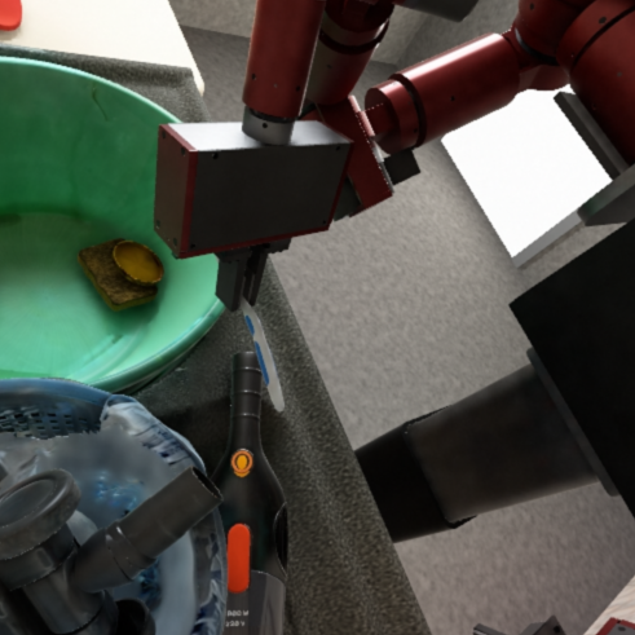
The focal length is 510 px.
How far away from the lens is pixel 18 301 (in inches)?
26.39

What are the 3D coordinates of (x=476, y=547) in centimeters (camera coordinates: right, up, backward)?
(52.3, -75.7, -166.6)

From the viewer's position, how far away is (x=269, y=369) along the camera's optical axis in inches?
17.07

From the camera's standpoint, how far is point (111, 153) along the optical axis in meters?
0.724

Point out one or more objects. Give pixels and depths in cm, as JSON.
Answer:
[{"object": "round lid", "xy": [126, 259], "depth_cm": 73.1}, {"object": "sponge", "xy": [102, 276], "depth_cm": 70.8}]

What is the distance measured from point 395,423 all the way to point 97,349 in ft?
4.137

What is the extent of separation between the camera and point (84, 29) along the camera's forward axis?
2.709 feet

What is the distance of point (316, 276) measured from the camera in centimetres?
192.5

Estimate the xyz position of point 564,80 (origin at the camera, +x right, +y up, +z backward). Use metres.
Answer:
(0.299, 0.286, -0.618)

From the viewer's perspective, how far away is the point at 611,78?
0.496m

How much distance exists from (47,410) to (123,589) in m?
0.198

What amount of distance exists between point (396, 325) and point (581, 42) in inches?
59.44

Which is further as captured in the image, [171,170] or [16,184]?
[16,184]

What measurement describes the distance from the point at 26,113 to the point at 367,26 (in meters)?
0.522

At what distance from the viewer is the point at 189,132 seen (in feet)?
1.125

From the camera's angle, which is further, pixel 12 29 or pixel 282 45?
pixel 12 29

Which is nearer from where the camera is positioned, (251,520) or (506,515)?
(251,520)

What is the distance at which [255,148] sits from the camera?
351 millimetres
